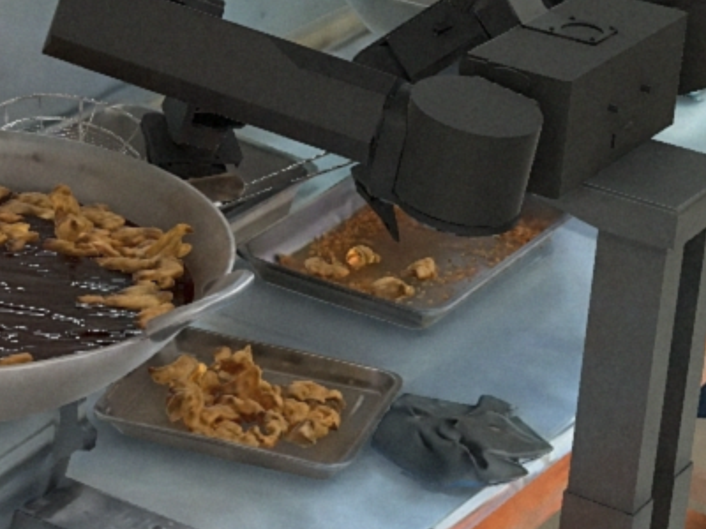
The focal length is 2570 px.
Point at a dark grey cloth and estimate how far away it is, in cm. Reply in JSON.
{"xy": [466, 448], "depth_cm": 265.6}
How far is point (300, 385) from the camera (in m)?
2.832
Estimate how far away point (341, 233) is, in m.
3.238
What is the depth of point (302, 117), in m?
2.316
